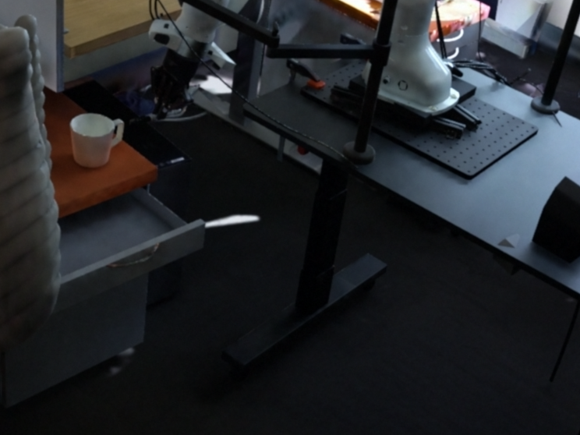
Query: Let me know the depth of the white mug at pixel (94,132).
Result: 8.1 ft
Query: Let me know the depth of point (184,158).
Result: 9.0 ft
Query: Let me know the depth of point (68,370).
Result: 8.7 ft
Query: Let me know the depth of point (337,294).
Result: 9.8 ft
Query: Let me know the depth of point (97,291).
Result: 7.5 ft
Query: Let me know the depth of point (92,175).
Result: 7.9 ft
Query: Could you estimate how far point (141,224) is from the camera?
Result: 8.1 ft
